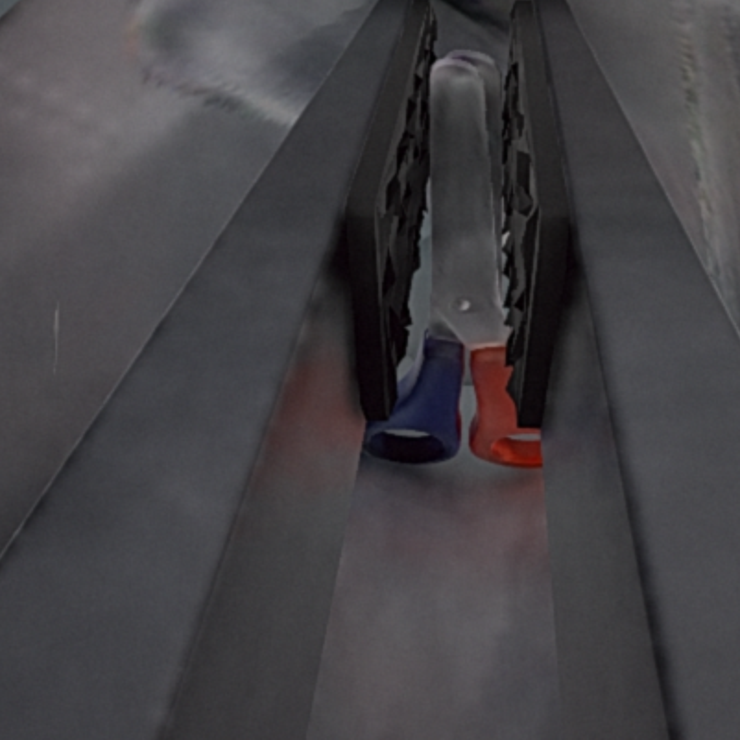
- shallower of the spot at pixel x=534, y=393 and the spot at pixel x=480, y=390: the spot at pixel x=534, y=393
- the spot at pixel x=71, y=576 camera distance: 2.6 cm
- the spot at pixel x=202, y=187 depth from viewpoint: 9.7 cm
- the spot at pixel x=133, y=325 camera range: 9.1 cm
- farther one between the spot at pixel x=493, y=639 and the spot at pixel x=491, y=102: the spot at pixel x=493, y=639
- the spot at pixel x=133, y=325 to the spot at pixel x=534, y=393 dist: 5.9 cm
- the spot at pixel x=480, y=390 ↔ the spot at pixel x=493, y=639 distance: 4.5 cm
